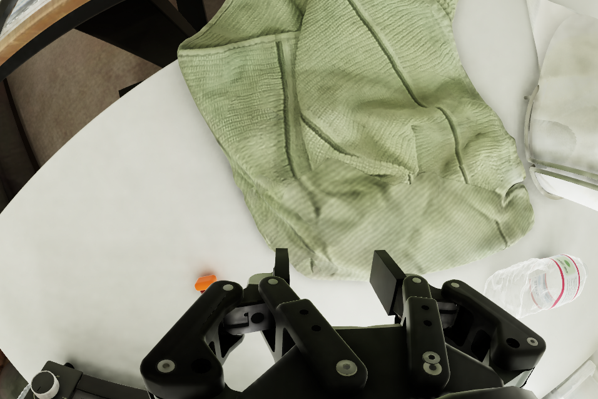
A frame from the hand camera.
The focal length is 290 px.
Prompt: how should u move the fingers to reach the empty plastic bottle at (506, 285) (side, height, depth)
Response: 7.9 inches to the right, 2.2 inches down and 1.7 inches forward.

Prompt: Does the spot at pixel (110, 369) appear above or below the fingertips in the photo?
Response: In the photo, the spot at pixel (110, 369) is below the fingertips.

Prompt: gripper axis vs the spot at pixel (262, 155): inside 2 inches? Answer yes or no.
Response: no

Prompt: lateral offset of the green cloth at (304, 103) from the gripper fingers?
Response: It comes to 0.5 inches to the left.

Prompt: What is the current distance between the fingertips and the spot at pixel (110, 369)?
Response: About 13.5 inches.

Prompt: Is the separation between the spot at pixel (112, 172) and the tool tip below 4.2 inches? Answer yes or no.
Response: no

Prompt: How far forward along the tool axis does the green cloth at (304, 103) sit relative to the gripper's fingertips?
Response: The green cloth at (304, 103) is 2.0 inches ahead.

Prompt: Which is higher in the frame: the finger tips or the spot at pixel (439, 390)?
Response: The finger tips are higher in the frame.

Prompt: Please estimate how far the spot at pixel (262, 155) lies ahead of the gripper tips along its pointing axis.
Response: 1.7 inches ahead.

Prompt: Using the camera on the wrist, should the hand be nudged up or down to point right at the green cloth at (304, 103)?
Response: That's a move up.

